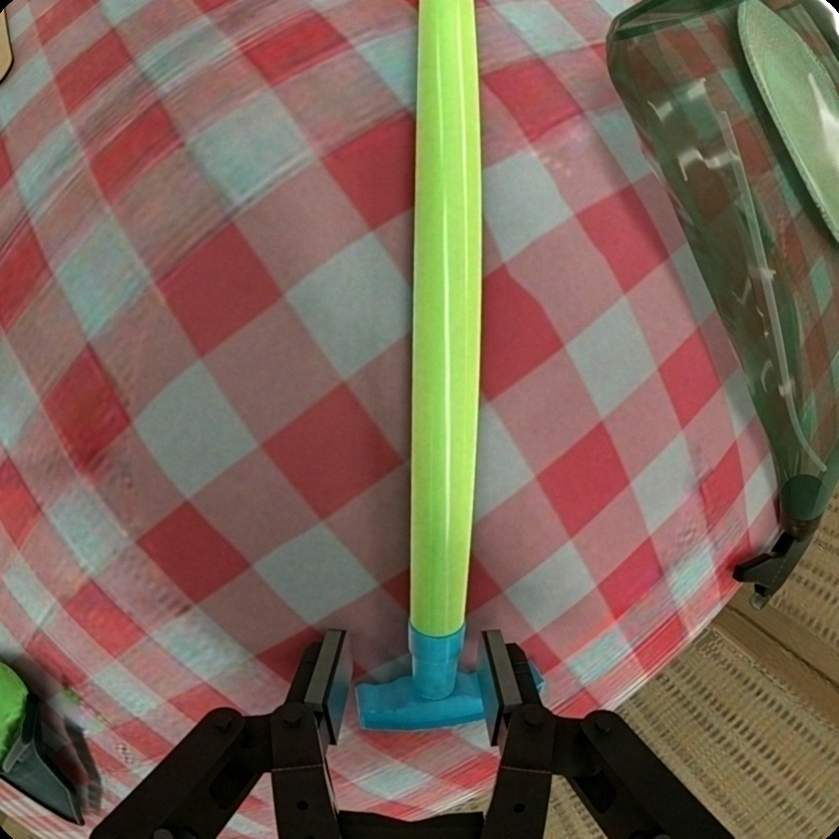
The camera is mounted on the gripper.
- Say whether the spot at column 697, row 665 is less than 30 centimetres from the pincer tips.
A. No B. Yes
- A.
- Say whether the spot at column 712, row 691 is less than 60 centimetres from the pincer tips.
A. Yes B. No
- A.
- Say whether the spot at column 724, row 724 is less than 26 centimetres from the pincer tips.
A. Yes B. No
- B.
